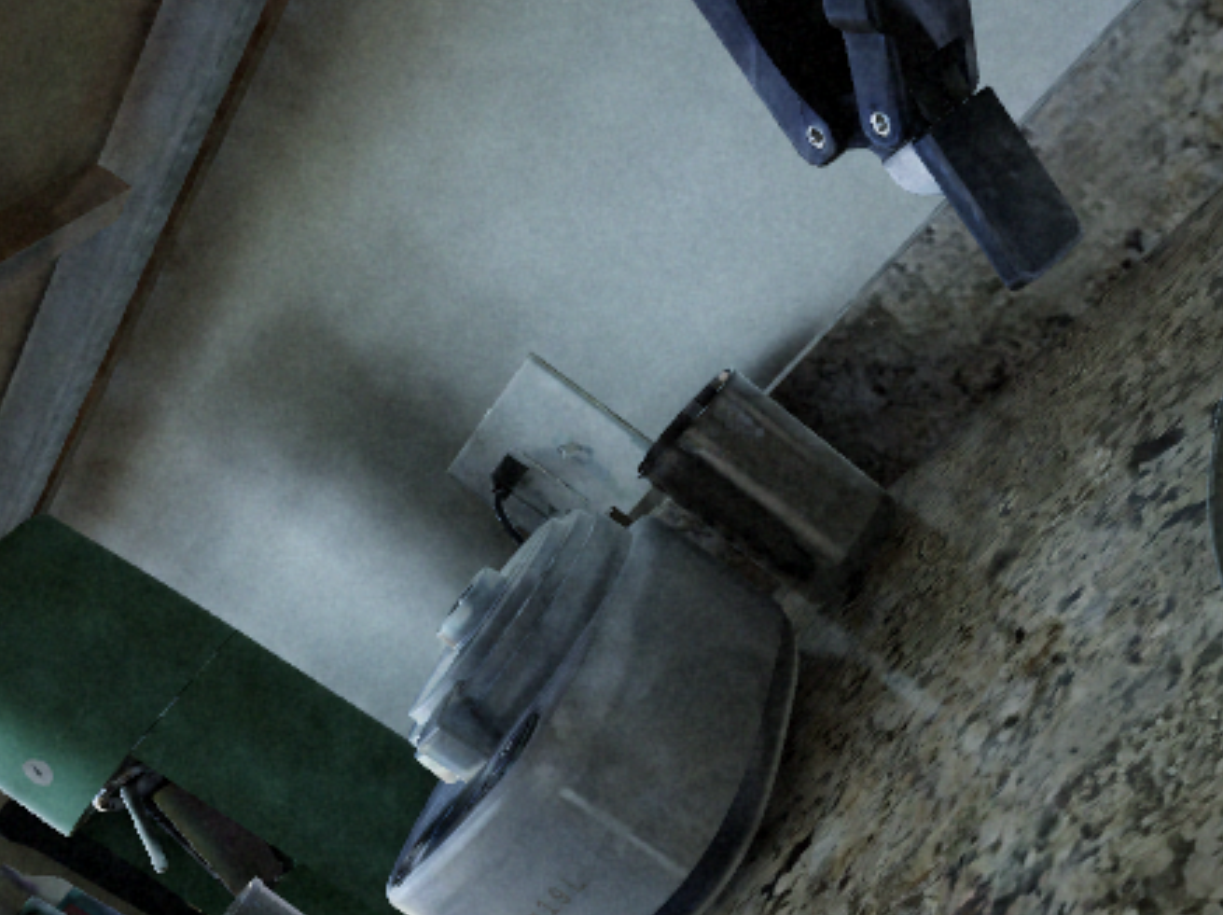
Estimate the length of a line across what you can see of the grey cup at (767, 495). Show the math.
Actual span: about 8.3 cm
Edge pixels: (729, 542), (816, 436)
Span in the image = sqrt((816 - 729)^2 + (542 - 436)^2) = 137 px
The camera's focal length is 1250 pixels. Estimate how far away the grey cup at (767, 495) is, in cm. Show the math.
Distance from the camera = focal length * actual span / span in the image = 1250 * 8.3 / 137 = 75.7 cm
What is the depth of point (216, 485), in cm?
98.0
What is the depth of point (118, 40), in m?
0.650
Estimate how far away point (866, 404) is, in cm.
79.2
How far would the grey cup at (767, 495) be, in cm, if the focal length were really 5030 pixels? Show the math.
Distance from the camera = focal length * actual span / span in the image = 5030 * 8.3 / 137 = 304.7 cm
